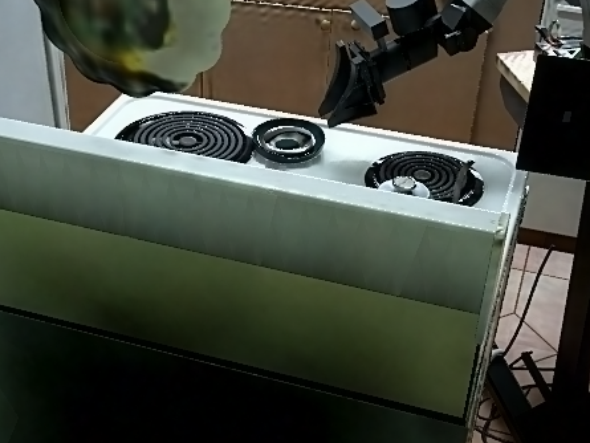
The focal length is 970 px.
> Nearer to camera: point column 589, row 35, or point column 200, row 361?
point column 200, row 361
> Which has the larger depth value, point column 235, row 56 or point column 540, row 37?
point column 235, row 56
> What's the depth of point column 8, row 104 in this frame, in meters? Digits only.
1.85
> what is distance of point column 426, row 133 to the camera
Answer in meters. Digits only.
2.92
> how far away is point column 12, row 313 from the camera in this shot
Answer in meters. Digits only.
1.34
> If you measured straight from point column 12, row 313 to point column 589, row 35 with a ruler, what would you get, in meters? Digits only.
1.06
